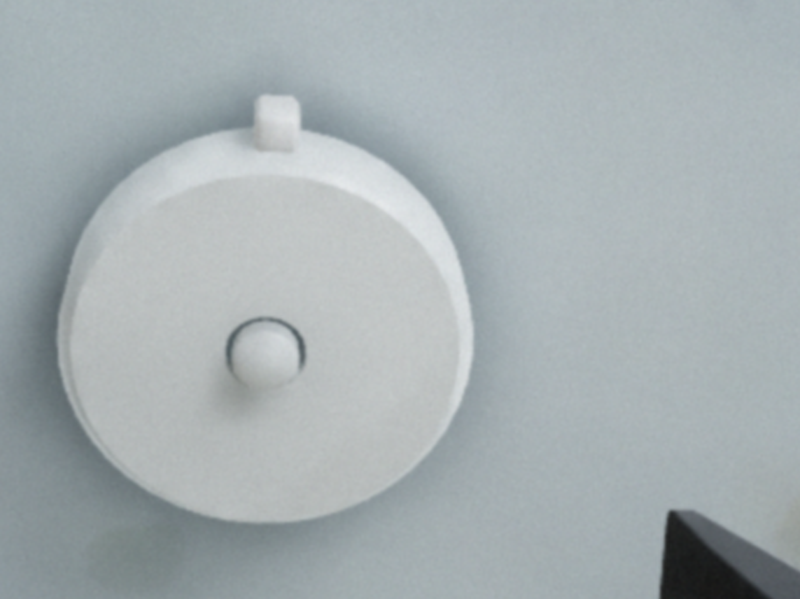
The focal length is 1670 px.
1. What two moves in the plane normal to the approach direction would put the TCP in line with the spot at pixel (166, 199)? Round it. Reply in plain English.
I'd say 1 cm left and 2 cm up.
2. The spot at pixel (129, 283) is the target. How far do I shift sideways and vertically to align? Round it. Reply in plain English.
Move the gripper 2 cm left and 1 cm up.
3. Can you confirm the jaws are lined up with the spot at pixel (222, 455) to within 5 cm? True or false?
true
4. how far forward along the gripper's pointing direction is the white tape measure near (171, 299) relative to the finger tips
Round it. Reply in plain English.
Estimated 6 cm.
